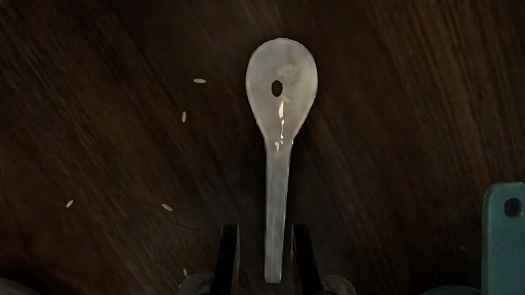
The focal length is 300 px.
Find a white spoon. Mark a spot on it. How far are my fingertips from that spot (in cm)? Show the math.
Where the fingertips would meet: pixel (265, 237), depth ≈ 13.9 cm
White spoon: pixel (286, 121), depth ≈ 16.5 cm
Forward = object depth - fingertip depth = 16.5 - 13.9 = 2.6 cm
Right of the fingertips ≈ 1.2 cm
Down from the fingertips ≈ -5.6 cm
Straight-line distance = √(forward² + right² + down²) = √(2.6² + 1.2² + (-5.6)²) = 6.3 cm
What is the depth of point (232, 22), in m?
0.154
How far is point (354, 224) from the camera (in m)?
0.186
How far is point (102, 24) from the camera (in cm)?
15.4
